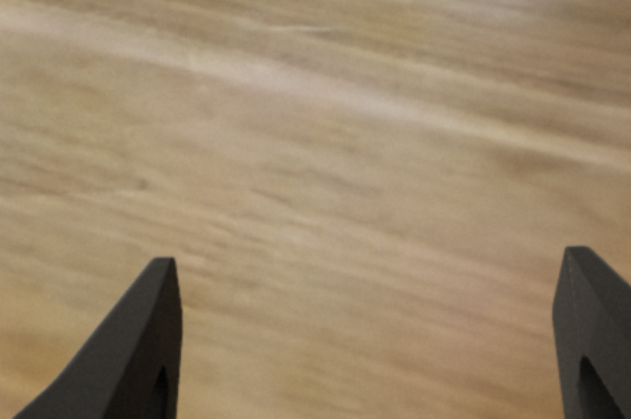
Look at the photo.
Q: Tell me how much farther the gripper must advance to line up with the spot at (57, 185).
A: 4.9 inches
B: 8.0 inches
A: A
Q: What distance lies between the spot at (47, 181) and the tips of the gripper?
A: 3.4 inches
B: 7.0 inches
C: 14.5 inches
D: 29.8 inches
A: B
Q: The spot at (57, 185) sits on which side of the fingers, left or right?
A: left
B: right
A: A
